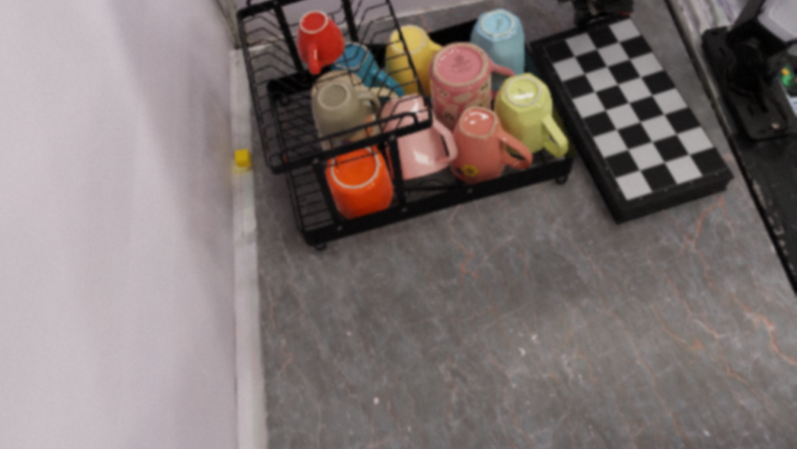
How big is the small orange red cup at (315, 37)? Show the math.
Physical span ≈ 7.1 cm
Opposite edges: (301, 19), (333, 62)
Apparent span = √((333 − 301)² + (62 − 19)²) = 54 px
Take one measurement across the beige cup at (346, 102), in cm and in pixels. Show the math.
Physical span ≈ 8.0 cm
Opposite edges: (313, 112), (375, 94)
Apparent span = √((375 − 313)² + (112 − 94)²) = 65 px
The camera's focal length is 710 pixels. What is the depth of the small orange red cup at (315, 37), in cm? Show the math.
Distance = focal length × physical span ÷ apparent span = 710 × 7.1 ÷ 54 = 93.4 cm
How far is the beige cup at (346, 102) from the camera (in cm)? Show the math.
Distance = focal length × physical span ÷ apparent span = 710 × 8.0 ÷ 65 = 87.4 cm
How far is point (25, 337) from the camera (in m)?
0.51
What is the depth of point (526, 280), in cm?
97.6
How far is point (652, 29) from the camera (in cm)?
113.4
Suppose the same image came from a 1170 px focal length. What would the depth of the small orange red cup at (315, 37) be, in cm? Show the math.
Distance = focal length × physical span ÷ apparent span = 1170 × 7.1 ÷ 54 = 153.8 cm
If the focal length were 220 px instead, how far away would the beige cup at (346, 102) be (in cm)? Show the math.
Distance = focal length × physical span ÷ apparent span = 220 × 8.0 ÷ 65 = 27.1 cm
